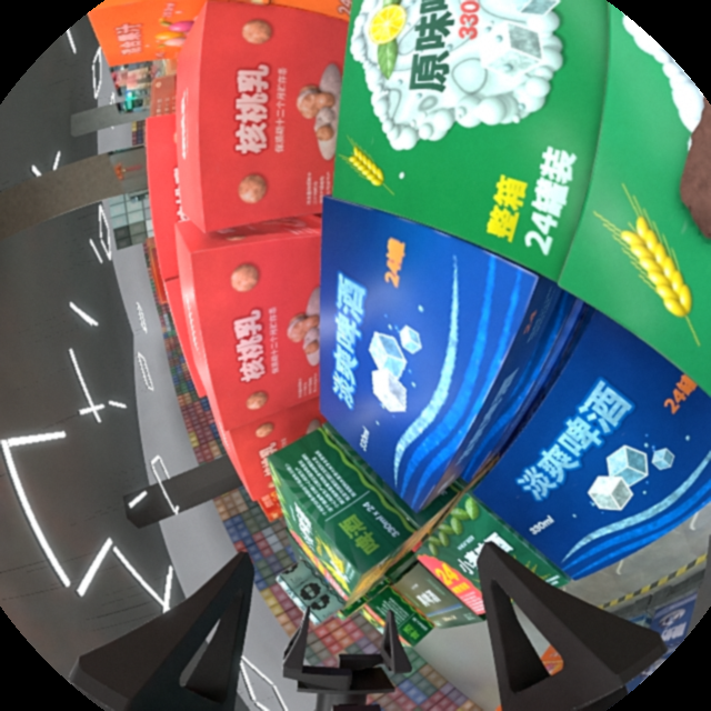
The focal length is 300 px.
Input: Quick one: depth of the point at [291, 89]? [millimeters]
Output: 297 mm.
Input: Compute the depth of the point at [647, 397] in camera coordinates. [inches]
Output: 8.0 in.
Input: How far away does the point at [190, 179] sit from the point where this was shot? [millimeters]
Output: 353 mm.
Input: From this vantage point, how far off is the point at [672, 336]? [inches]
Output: 4.0 in.
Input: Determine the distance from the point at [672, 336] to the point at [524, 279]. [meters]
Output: 0.115 m.
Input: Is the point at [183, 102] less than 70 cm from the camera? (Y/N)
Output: Y.
